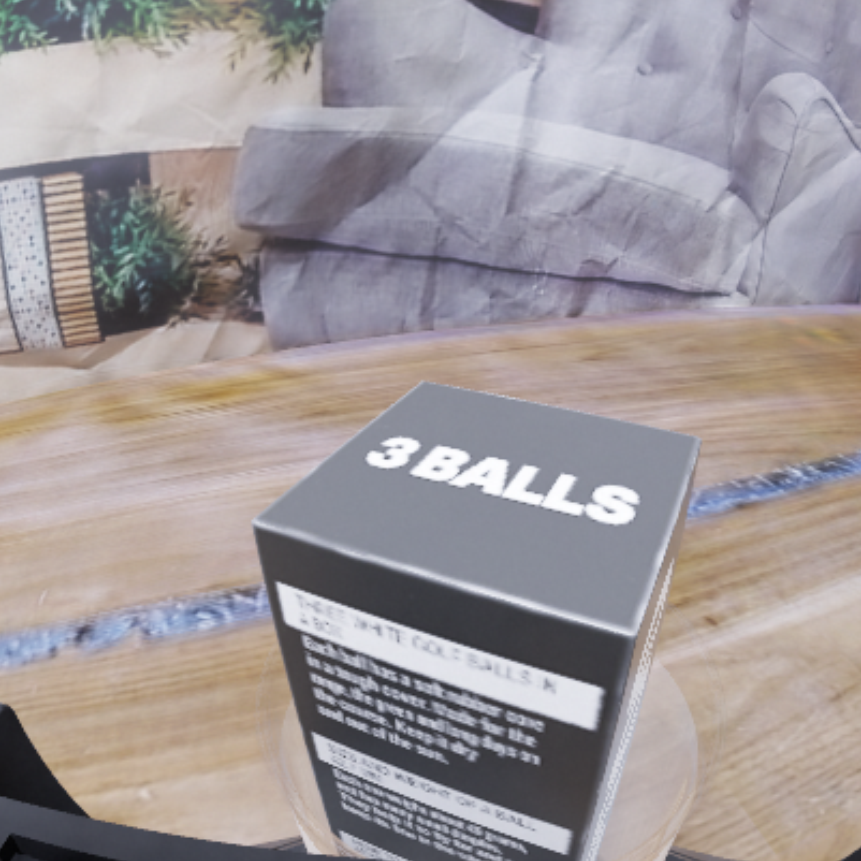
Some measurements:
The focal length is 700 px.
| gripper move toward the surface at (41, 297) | left by 29.4 cm, up by 11.7 cm and forward by 29.0 cm |
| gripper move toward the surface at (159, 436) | left by 19.0 cm, up by 3.1 cm and forward by 24.9 cm |
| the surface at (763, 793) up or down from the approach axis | down |
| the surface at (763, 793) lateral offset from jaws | right by 8.4 cm |
